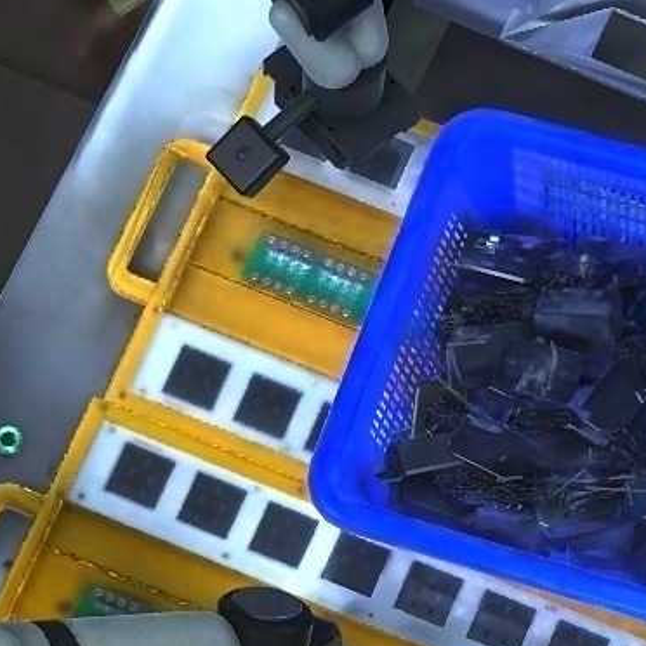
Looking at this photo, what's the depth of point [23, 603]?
9.1 feet
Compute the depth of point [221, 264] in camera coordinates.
9.4 feet
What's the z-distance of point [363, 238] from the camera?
9.4 feet
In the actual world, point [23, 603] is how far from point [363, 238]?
1.2 feet
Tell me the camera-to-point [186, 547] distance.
9.1 feet
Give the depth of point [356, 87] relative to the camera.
8.5 feet
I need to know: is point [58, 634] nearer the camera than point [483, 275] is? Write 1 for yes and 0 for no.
1
